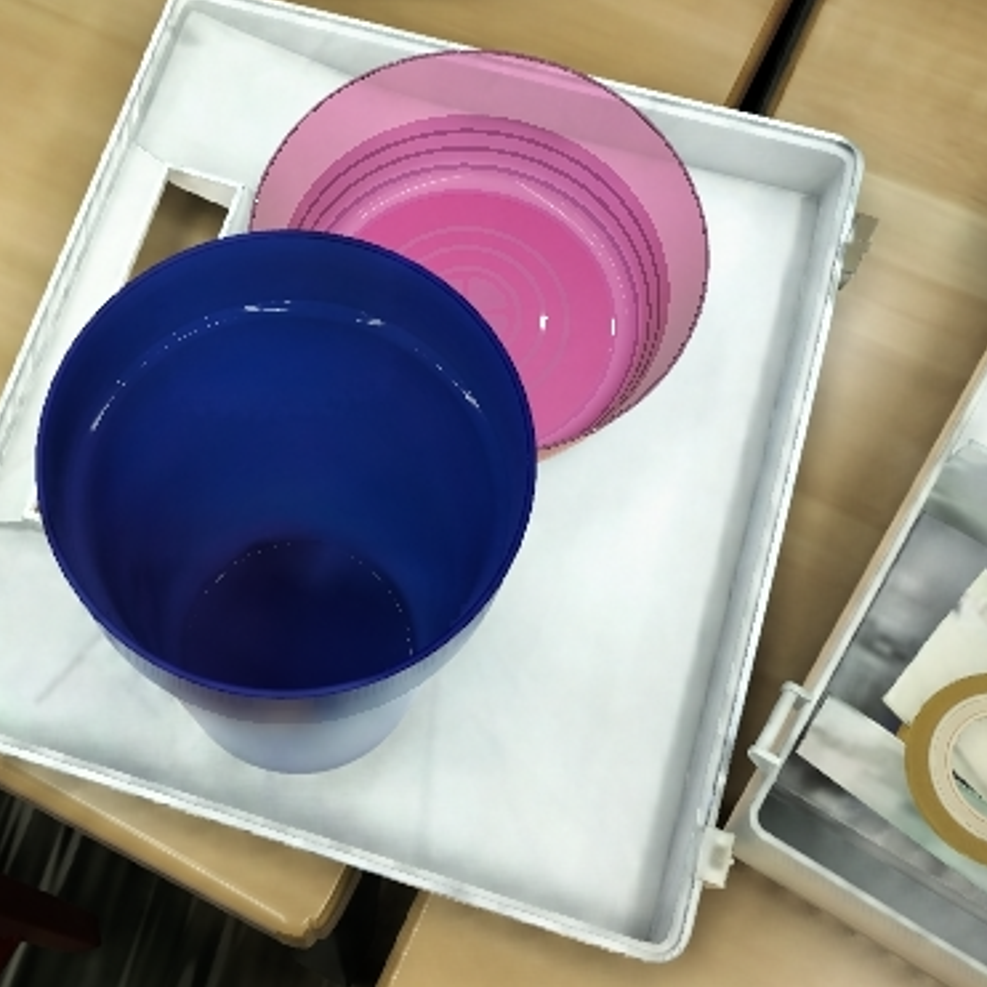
Measured across, the blue cup comes to 9.1 cm.
